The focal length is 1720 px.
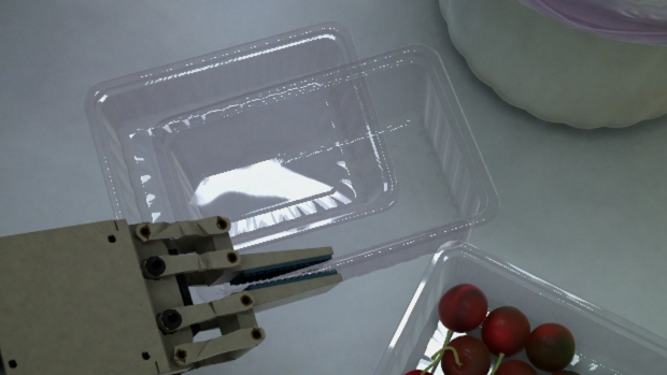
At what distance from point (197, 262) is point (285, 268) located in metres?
0.054

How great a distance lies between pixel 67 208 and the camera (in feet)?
3.539

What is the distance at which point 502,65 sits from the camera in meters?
1.041

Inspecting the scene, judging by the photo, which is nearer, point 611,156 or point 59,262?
point 59,262

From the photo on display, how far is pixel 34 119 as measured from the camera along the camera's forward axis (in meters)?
1.093

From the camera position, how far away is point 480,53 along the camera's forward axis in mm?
1056

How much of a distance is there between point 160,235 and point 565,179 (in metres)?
0.328

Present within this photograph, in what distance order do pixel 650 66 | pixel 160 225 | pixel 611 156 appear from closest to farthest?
pixel 160 225 → pixel 650 66 → pixel 611 156

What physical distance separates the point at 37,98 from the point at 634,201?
385 mm

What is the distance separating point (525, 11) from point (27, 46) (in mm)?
346

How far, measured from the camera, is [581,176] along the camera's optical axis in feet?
3.595

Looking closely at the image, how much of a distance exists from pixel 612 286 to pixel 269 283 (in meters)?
0.278

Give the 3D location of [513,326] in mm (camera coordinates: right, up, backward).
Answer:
(108, -83, -1037)

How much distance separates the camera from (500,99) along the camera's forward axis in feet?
3.633

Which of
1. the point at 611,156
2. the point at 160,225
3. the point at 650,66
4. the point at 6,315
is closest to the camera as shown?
the point at 6,315

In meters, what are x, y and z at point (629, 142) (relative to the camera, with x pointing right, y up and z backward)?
(0.189, 0.029, -1.103)

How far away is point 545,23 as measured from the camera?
928 mm

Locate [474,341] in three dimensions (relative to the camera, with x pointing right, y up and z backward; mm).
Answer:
(85, -93, -1038)

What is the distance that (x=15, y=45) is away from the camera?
43.51 inches

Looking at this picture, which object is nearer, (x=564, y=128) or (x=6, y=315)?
(x=6, y=315)

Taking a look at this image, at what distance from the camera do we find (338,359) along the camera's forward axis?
1.060 metres

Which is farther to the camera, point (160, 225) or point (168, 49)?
point (168, 49)

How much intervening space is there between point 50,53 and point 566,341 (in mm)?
374
